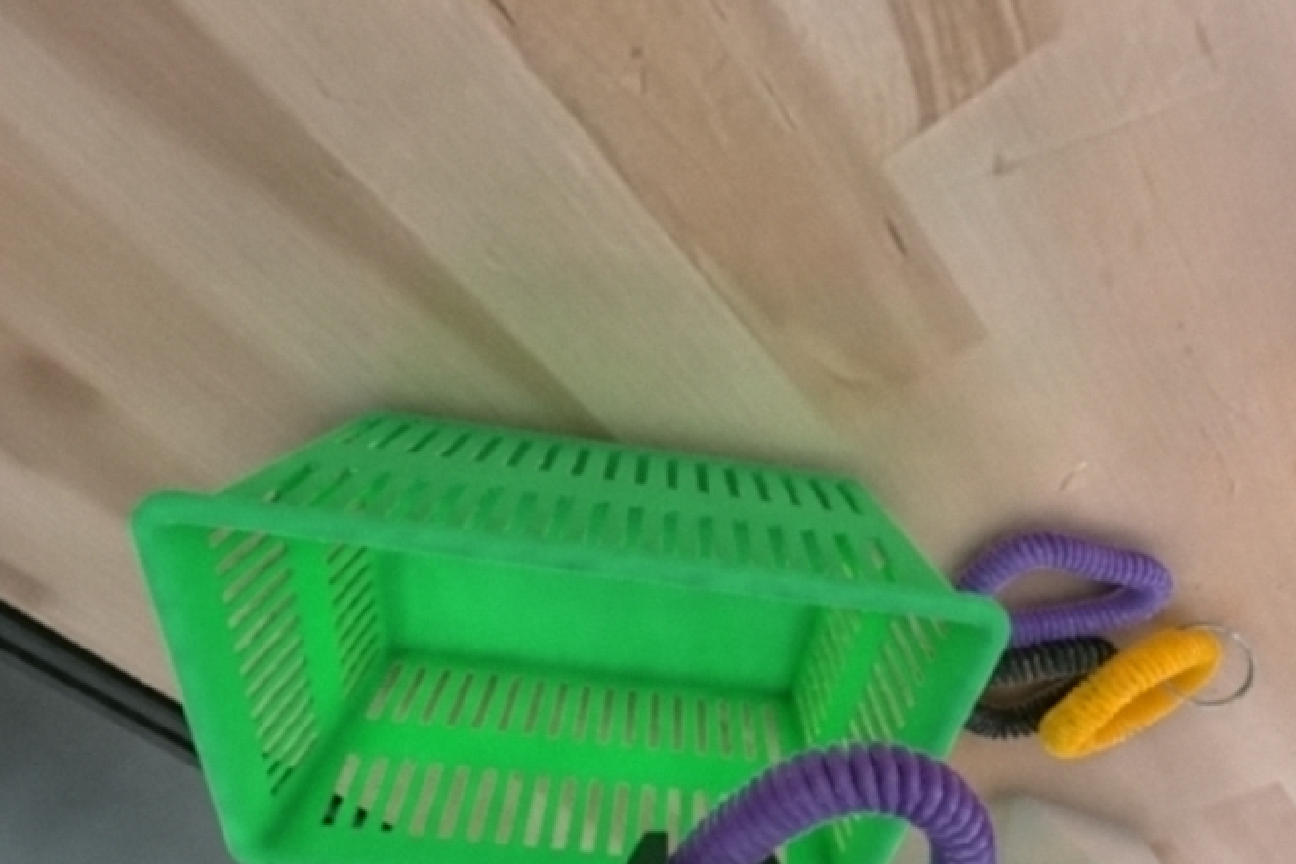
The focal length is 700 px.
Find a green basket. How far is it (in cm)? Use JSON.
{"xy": [660, 588], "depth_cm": 20.1}
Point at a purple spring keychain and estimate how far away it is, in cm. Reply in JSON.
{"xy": [789, 796], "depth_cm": 9.9}
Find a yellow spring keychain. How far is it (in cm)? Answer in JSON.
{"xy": [1080, 732], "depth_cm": 19.4}
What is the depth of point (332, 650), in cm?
18.3
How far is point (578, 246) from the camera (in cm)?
15.4
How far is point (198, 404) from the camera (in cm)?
17.5
